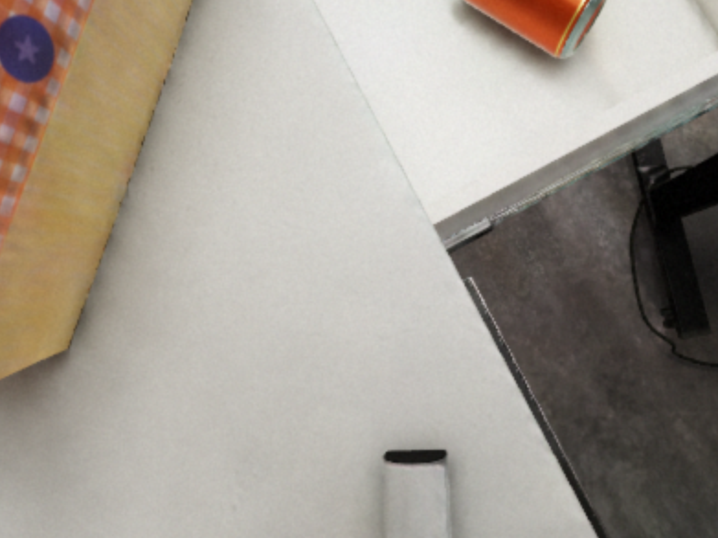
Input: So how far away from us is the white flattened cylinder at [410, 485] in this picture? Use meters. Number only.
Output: 0.172
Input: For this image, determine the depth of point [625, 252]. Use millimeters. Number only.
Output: 923
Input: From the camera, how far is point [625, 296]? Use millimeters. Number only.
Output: 916
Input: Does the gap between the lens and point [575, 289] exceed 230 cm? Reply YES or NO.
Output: NO
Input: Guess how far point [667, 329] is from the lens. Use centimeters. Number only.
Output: 88.5
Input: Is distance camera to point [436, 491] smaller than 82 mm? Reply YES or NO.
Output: NO
